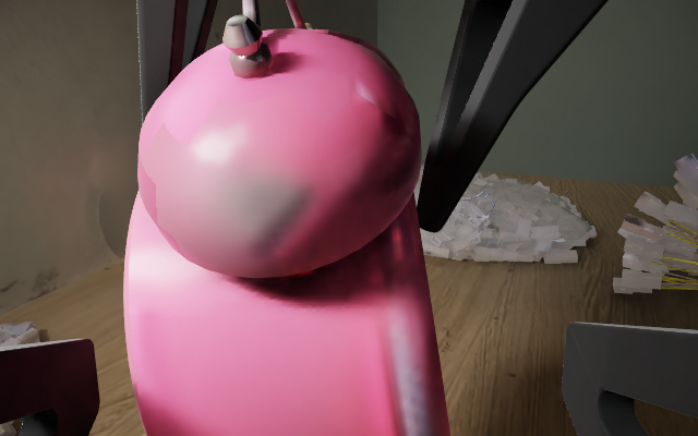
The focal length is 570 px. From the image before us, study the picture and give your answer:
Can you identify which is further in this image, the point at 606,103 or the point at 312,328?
the point at 606,103

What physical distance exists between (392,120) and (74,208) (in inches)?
18.32

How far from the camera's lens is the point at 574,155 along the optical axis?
41.52 inches

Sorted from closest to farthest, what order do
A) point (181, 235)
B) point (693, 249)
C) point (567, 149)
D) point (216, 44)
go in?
point (181, 235) < point (693, 249) < point (216, 44) < point (567, 149)

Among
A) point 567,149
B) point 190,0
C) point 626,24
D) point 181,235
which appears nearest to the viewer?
point 181,235

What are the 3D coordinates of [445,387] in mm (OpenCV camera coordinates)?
(57, 100, 334)

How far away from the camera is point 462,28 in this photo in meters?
0.152

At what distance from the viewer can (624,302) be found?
1.443 ft

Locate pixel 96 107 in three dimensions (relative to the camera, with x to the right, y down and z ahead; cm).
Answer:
(-21.9, -9.6, 49.3)

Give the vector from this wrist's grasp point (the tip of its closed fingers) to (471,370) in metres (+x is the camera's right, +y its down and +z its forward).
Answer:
(0.079, 0.067, 0.247)

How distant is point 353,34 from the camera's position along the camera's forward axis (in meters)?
1.015

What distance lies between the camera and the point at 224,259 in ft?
0.277

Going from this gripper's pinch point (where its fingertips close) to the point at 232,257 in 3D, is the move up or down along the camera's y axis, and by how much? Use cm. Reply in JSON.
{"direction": "up", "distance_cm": 2.1}

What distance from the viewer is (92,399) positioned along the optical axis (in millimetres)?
103

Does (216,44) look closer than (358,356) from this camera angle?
No

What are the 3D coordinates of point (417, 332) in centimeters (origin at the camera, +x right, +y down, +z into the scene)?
(1.1, 1.9, 9.3)

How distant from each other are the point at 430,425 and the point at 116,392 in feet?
0.935

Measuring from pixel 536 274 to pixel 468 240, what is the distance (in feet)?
0.211

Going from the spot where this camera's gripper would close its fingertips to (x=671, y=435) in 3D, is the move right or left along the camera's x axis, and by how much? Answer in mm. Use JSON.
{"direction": "right", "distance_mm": 170}

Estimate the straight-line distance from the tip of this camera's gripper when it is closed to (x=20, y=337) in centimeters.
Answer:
33.7

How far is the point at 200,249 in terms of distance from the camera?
8.4 cm

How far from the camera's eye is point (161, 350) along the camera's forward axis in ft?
0.313

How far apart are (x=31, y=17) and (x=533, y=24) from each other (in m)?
0.435

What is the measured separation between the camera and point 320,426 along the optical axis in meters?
0.096

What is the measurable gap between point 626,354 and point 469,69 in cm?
8.6

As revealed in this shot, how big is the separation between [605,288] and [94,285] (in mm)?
421

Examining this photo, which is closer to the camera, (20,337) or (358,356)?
(358,356)
